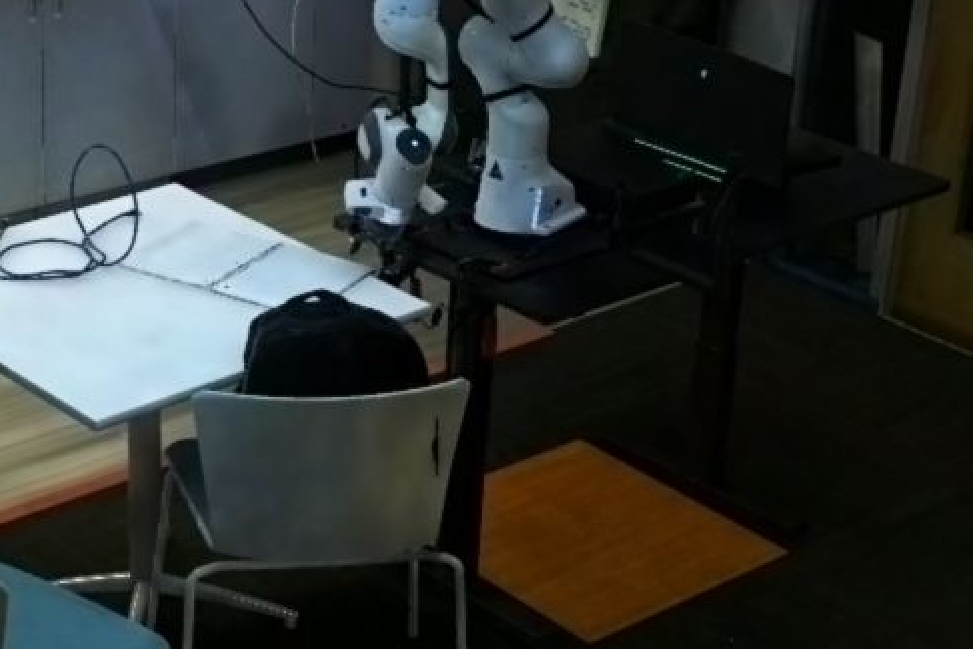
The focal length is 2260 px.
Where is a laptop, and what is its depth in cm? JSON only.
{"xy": [729, 105], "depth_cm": 437.8}
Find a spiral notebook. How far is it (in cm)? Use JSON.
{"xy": [181, 255], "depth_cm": 427.9}
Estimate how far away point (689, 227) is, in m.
4.430
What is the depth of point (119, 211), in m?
4.478
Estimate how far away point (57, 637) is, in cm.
356.7
